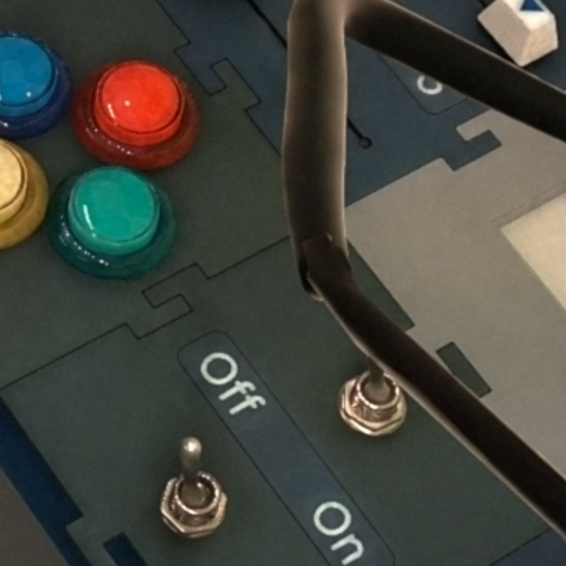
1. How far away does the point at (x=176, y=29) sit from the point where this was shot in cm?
69.0
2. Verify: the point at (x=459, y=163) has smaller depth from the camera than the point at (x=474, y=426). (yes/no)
no
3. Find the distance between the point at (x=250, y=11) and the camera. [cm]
69.7
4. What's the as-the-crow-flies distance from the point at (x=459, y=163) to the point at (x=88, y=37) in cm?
10.3
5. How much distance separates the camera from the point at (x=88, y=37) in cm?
68.4
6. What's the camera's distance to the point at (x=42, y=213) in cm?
65.1
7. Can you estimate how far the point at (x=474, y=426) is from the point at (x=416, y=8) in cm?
40.1
